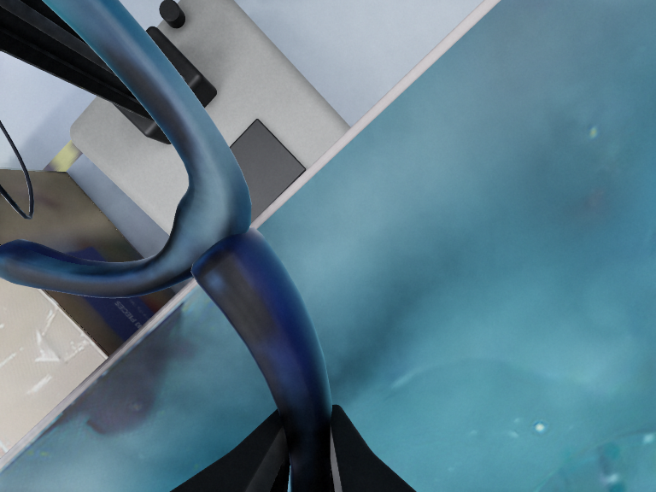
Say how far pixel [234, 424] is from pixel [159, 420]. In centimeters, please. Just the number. 3.8
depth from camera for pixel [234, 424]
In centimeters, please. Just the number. 15.1
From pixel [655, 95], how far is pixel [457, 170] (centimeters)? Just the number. 8.9
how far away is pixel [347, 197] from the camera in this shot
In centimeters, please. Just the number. 13.6
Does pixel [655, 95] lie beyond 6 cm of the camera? Yes
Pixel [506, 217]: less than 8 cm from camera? No
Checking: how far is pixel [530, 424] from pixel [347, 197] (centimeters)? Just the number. 14.6
